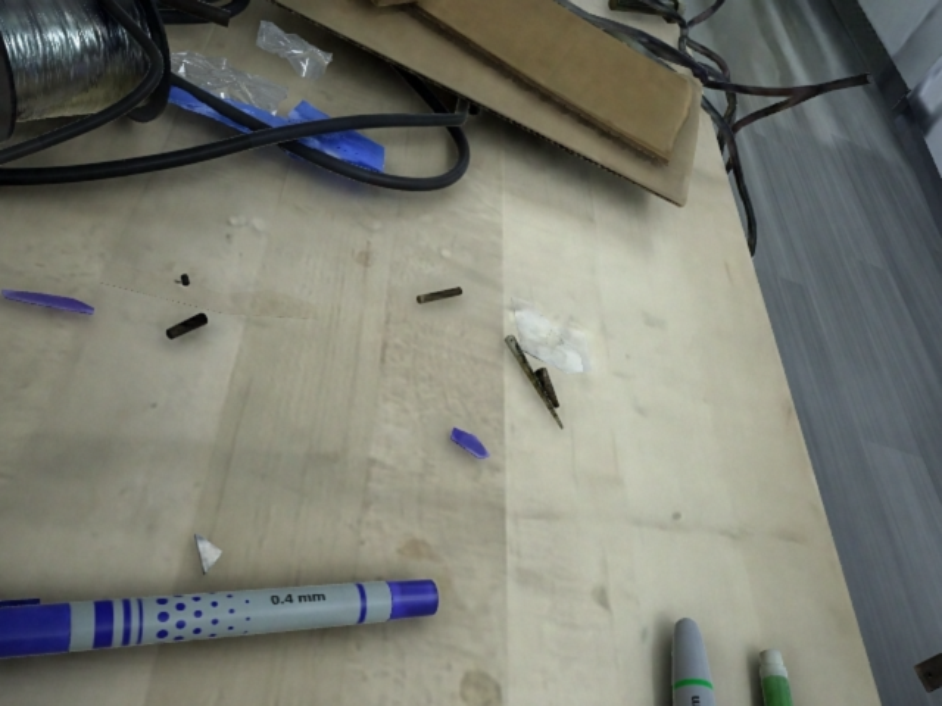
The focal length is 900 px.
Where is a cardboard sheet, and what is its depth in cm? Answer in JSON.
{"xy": [537, 58], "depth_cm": 42.7}
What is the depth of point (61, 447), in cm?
24.2
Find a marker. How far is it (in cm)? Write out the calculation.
Pixel: (371, 599)
Edge pixels: (70, 626), (438, 600)
Apparent size = √((438 - 70)² + (626 - 600)²) = 369 px
Physical size ≈ 9.1 cm
Distance = focal length × physical size / apparent size = 900 × 9.1 / 369 = 22.2 cm
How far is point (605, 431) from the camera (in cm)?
33.0
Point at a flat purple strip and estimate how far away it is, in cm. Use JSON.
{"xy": [47, 302], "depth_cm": 26.7}
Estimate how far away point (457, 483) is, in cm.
28.8
